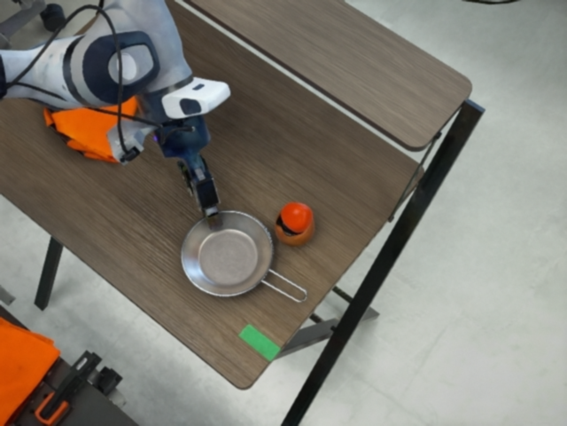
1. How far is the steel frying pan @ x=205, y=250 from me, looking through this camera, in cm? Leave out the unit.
122
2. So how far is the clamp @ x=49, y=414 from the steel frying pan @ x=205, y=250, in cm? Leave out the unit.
32
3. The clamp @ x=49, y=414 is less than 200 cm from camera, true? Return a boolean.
true
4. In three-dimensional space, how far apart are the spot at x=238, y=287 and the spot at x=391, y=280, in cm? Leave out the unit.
83
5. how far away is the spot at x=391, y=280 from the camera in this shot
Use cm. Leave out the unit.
195
